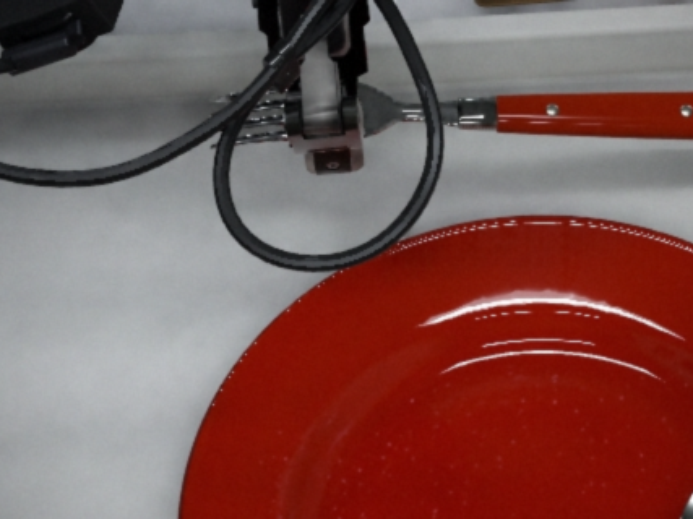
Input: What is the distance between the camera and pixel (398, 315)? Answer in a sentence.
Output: It's roughly 4.0 ft from the lens.
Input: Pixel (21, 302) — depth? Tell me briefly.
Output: 4.1 ft, roughly.
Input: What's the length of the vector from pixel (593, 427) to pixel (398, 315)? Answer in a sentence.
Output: That's roughly 0.3 ft.
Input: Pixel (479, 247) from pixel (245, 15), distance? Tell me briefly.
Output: Around 0.5 ft, point to point.
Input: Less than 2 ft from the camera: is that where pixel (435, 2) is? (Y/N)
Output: N.
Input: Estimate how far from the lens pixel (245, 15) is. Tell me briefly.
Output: Estimated at 4.4 ft.
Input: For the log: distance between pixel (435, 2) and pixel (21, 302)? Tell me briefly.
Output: Roughly 0.7 ft.
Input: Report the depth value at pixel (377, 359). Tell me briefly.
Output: Estimated at 4.0 ft.
